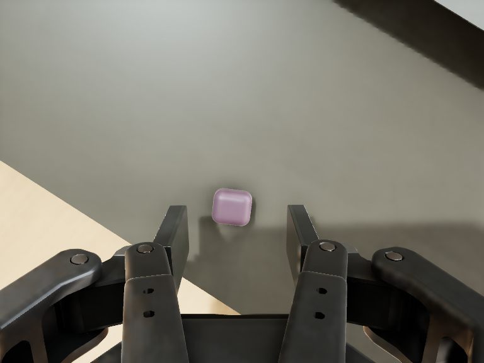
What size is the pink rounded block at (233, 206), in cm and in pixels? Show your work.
Actual size ≈ 1.8 cm
Endpoints: (213, 204), (250, 209)
Size in the image = √((250 - 213)² + (209 - 204)²) = 37 px
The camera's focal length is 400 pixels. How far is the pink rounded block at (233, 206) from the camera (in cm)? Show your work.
Depth = focal length · actual size / size in the image = 400 · 1.8 / 37 = 19.5 cm
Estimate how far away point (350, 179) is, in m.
0.192
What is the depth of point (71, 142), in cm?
19.2
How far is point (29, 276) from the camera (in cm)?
10.4
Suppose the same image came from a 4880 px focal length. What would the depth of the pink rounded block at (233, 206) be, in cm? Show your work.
Depth = focal length · actual size / size in the image = 4880 · 1.8 / 37 = 237.4 cm
